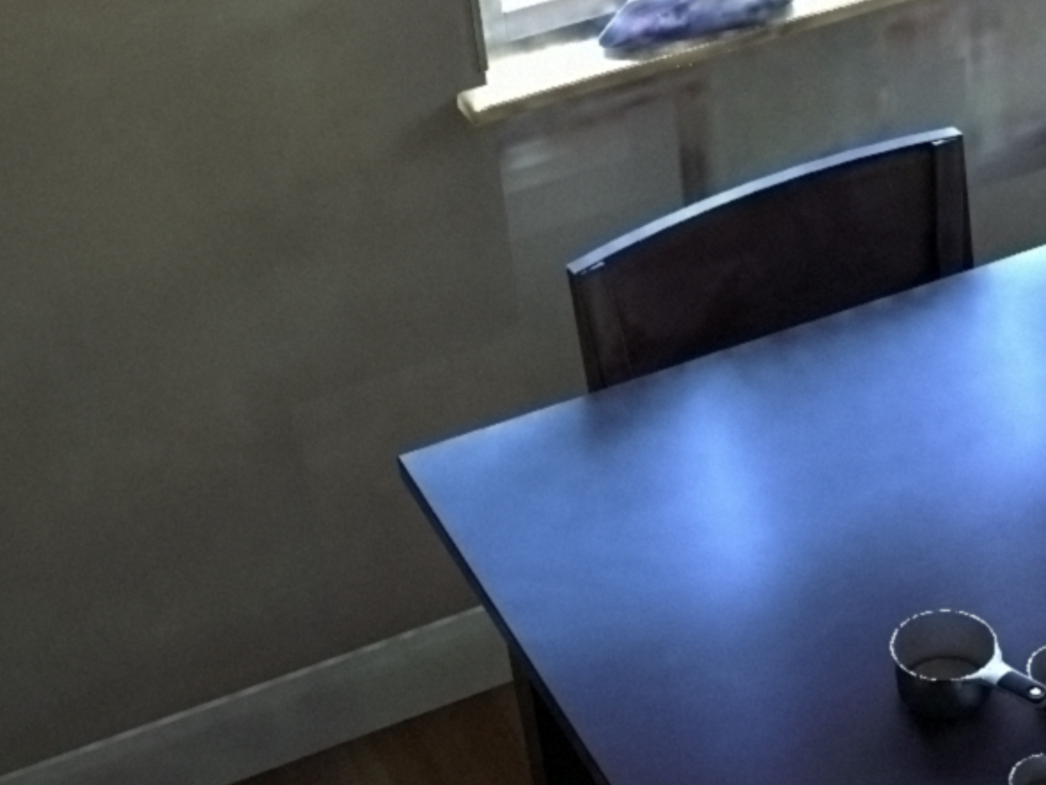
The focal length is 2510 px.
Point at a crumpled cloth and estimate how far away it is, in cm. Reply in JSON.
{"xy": [671, 4], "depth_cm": 281.4}
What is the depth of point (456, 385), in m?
2.98
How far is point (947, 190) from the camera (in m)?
2.58
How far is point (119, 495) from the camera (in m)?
2.85
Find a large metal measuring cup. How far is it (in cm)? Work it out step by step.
Location: (949, 681)
Endpoints: (967, 613), (975, 710)
Apparent size = √((975 − 967)² + (710 − 613)²) = 97 px
Physical size ≈ 8.3 cm
Depth = focal length × physical size ÷ apparent size = 2510 × 8.3 ÷ 97 = 214.8 cm
